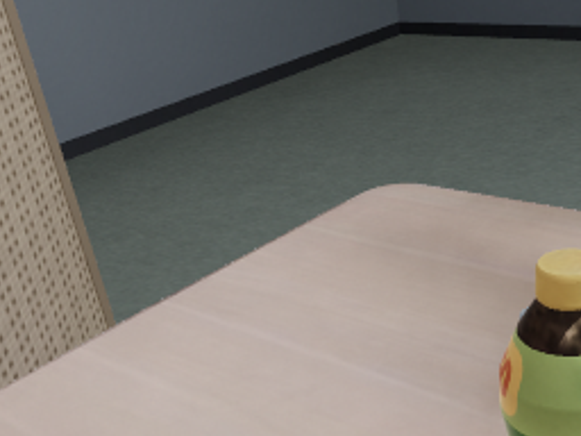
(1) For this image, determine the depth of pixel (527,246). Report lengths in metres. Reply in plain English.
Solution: About 0.786 m.
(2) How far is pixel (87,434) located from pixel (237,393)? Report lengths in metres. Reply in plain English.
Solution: Estimated: 0.111 m.
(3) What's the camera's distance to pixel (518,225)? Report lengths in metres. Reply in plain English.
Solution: Looks like 0.832 m.
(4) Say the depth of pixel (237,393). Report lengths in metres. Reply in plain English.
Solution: Depth: 0.645 m.
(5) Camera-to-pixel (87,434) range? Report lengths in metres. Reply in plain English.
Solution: The depth is 0.634 m.
